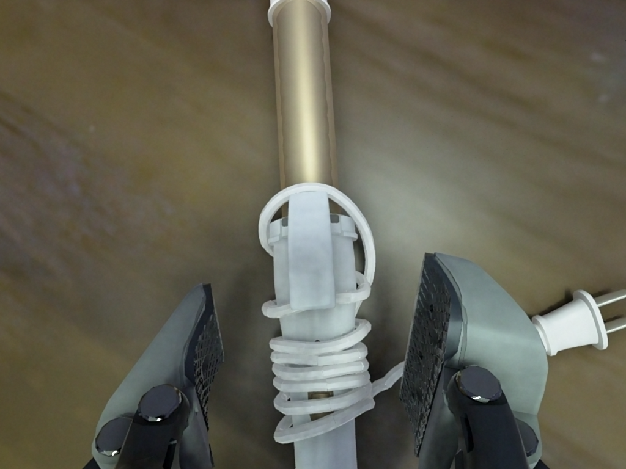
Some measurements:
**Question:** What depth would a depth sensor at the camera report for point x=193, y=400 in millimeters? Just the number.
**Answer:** 84

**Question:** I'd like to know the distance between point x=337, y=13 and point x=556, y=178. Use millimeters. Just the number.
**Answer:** 133

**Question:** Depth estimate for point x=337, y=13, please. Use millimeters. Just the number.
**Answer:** 200

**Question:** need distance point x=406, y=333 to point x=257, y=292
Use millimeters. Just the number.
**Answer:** 72

